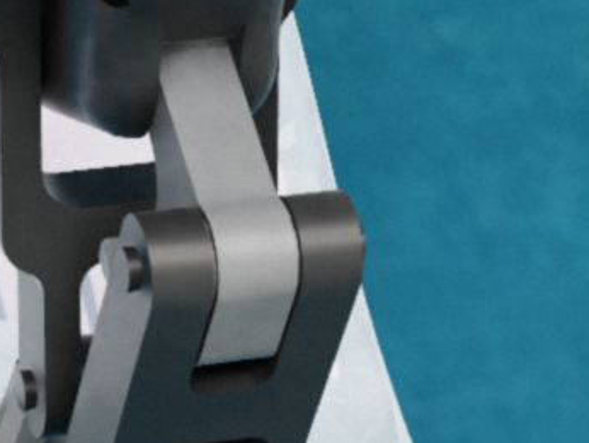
**Question:** Compare the depth of the spot at pixel [152, 99] and the spot at pixel [474, 142]; which is closer to the camera? Answer in a sentence.
**Answer:** Of the spot at pixel [152, 99] and the spot at pixel [474, 142], the one in front from the camera's view is the spot at pixel [152, 99].

**Question:** How much distance lies between the spot at pixel [116, 31] and the spot at pixel [419, 431], point to point? Answer in a sentence.
**Answer:** The spot at pixel [419, 431] lies at a distance from the spot at pixel [116, 31] of about 16 cm.

**Question:** At what distance from the camera does the spot at pixel [217, 154] appear? Answer in a sentence.
**Answer:** The spot at pixel [217, 154] lies at roughly 45 cm from the camera.

**Question:** The spot at pixel [152, 99] from the spot at pixel [474, 142], distance? Answer in a sentence.
**Answer:** Measured point to point, the spot at pixel [152, 99] and the spot at pixel [474, 142] are 18 cm apart.

